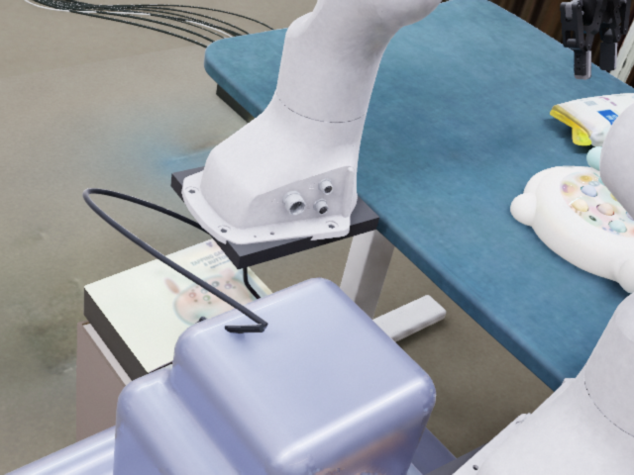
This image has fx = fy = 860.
distance camera to the spot at (195, 177) (centimeters) = 107.4
the spot at (524, 92) camera depth (centimeters) = 147.1
line length the spot at (379, 34) to the spot at (195, 177) (centimeters) = 31.5
the spot at (572, 76) vs the spot at (379, 34) depth delta (centimeters) = 66.9
the spot at (496, 209) z-depth (centimeters) = 117.8
the spot at (524, 92) ↔ the spot at (572, 76) distance (centimeters) = 14.4
sensor-to-spot at (226, 243) distance (centimeters) = 99.8
